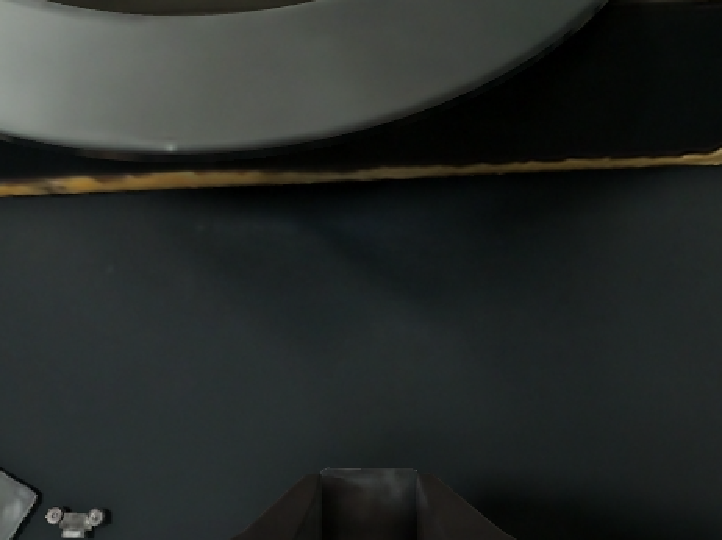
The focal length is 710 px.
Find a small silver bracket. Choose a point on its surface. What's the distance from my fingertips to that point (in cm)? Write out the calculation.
Where the fingertips would meet: pixel (369, 507), depth ≈ 12.2 cm
Small silver bracket: pixel (75, 520), depth ≈ 16.5 cm
Ahead = object depth − fingertip depth = 16.5 − 12.2 = 4.3 cm
Right of the fingertips ≈ -6.7 cm
Down from the fingertips ≈ 2.0 cm
Distance = √(ahead² + right² + down²) = √(4.3² + (-6.7)² + 2.0²) = 8.2 cm
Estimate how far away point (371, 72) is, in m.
0.127
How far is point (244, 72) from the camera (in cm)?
12.6
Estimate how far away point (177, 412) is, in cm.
17.6
